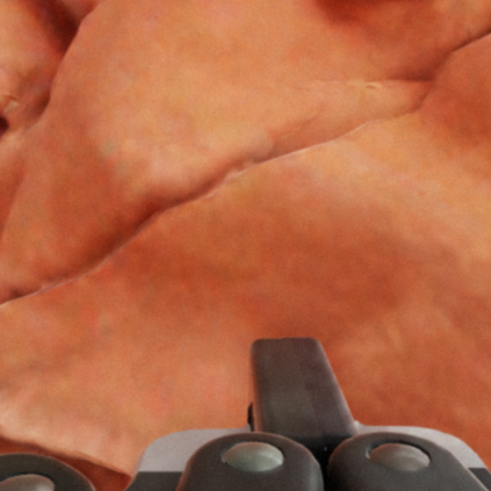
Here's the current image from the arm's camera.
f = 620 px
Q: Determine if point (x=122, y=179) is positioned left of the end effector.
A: Yep.
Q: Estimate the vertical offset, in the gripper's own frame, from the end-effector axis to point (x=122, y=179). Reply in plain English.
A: From the hand camera's perspective, point (x=122, y=179) is offset from the gripper centerline by 3.2 cm up.
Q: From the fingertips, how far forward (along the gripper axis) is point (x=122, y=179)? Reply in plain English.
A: Counting only the direction the gripper points, point (x=122, y=179) is ahead of the jaw tips by 4.8 cm.
